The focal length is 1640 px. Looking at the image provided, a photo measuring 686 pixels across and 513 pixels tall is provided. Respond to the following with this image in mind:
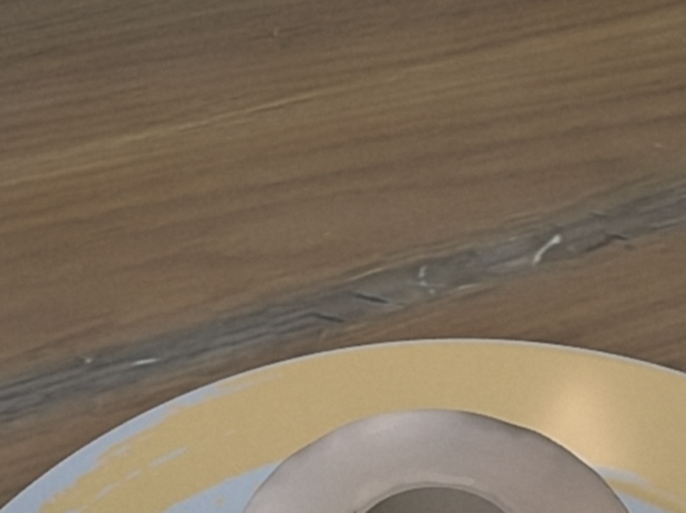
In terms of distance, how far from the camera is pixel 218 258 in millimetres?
468

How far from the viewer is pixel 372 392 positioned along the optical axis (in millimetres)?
410

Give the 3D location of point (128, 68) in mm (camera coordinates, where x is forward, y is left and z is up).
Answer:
(540, 70, 61)

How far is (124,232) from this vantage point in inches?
18.83

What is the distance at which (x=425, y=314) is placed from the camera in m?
0.448

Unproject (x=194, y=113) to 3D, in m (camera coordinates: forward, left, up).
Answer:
(0.521, 0.046, 0.045)

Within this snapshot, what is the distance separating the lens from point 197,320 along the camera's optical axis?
1.475 ft

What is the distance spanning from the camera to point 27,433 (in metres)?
0.420

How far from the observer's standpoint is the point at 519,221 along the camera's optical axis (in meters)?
0.476

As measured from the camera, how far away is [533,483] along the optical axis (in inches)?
11.34

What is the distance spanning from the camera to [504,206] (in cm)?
48.2

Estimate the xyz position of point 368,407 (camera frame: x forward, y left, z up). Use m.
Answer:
(0.409, -0.006, -0.038)

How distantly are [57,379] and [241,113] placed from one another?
4.84 inches

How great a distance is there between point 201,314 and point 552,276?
0.098 metres
